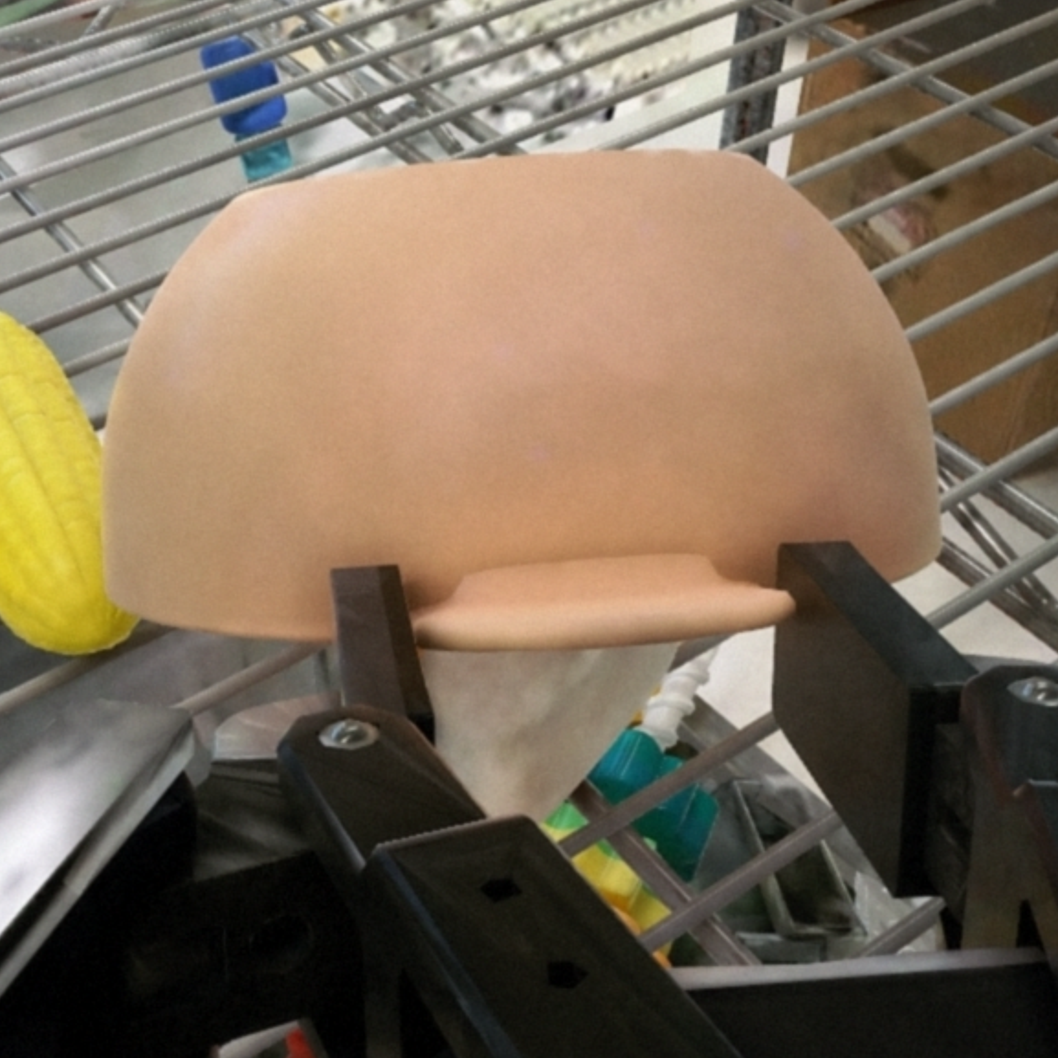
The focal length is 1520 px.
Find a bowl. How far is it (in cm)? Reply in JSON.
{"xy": [650, 473], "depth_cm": 16.6}
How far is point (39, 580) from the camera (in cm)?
25.7
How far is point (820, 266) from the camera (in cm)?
18.6
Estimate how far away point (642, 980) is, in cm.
8.4
